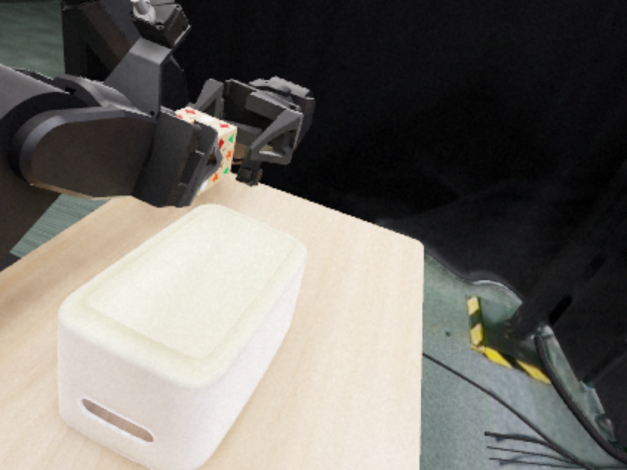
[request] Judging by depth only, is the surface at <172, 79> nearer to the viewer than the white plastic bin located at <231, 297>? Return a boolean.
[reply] false
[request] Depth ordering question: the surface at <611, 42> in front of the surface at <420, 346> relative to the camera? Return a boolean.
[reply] false
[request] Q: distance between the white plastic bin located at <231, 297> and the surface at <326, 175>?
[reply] ~61.3in
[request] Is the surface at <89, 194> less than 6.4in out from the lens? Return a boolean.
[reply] false
